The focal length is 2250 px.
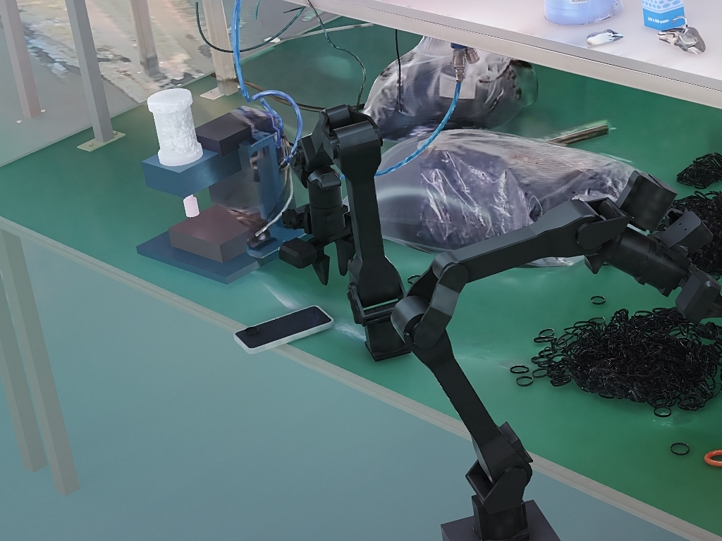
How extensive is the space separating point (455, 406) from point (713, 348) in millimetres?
632

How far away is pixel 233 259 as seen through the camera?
13.291 feet

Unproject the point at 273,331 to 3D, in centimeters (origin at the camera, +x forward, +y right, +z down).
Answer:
(380.4, -14.9, 10.3)

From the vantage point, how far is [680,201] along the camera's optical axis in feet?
13.000

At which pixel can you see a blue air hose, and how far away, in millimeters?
(427, 144), 3980 millimeters

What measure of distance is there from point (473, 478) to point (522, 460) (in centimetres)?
9.4

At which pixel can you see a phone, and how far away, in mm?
(293, 322), 3821 mm

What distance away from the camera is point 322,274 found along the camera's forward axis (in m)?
3.871

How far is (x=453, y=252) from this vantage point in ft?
9.733

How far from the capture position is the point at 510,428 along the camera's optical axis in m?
3.086

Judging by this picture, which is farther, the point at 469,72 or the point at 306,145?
the point at 469,72

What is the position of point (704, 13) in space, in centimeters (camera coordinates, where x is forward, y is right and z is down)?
(362.9, 55.5, -41.5)

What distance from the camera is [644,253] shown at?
9.834 ft

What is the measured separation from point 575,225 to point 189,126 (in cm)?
124.0

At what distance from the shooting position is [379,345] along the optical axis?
3.662 m

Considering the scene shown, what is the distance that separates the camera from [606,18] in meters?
3.656

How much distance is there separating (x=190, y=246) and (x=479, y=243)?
1222 mm

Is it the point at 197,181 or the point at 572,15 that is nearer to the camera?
the point at 572,15

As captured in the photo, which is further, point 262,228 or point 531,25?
point 262,228
